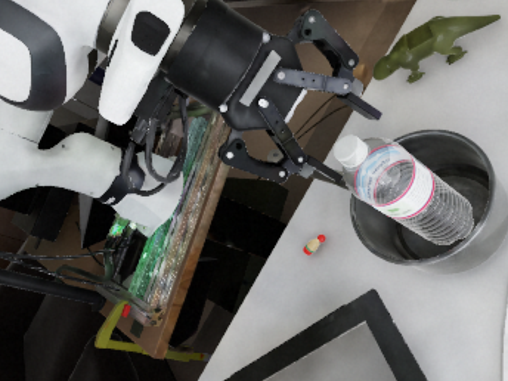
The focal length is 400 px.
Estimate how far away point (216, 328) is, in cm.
176.9
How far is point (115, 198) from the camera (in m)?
0.783
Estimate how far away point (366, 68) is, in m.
1.720
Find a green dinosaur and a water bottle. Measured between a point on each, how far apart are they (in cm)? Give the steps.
Green dinosaur: pixel (442, 36), depth ~ 51.7 cm
Water bottle: pixel (428, 217), depth ~ 39.4 cm
Offset across the image ~ 23.4 cm
Depth offset = 51.7 - 39.4 = 12.3 cm
Total distance = sqrt(offset across the image**2 + depth offset**2) = sqrt(23.4**2 + 12.3**2) = 26.4 cm
